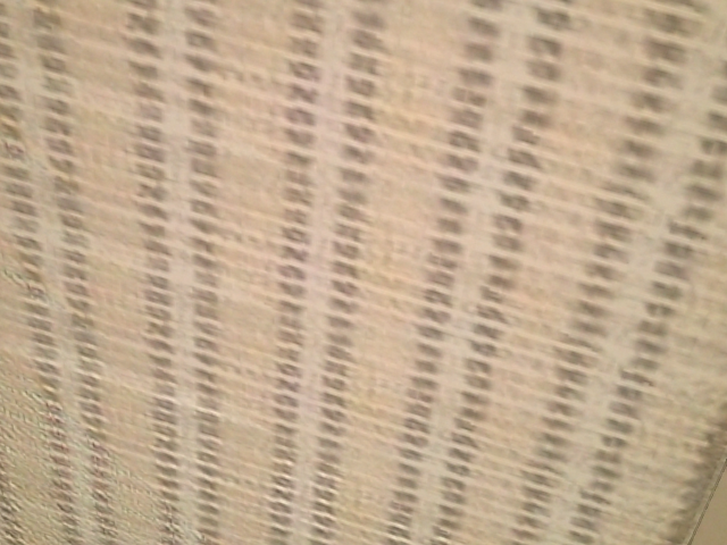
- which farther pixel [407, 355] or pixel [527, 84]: Pixel [407, 355]
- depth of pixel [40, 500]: 0.975 m
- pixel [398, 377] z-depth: 0.790 m
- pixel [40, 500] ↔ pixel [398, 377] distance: 0.276 m
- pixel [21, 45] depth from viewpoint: 0.699 m
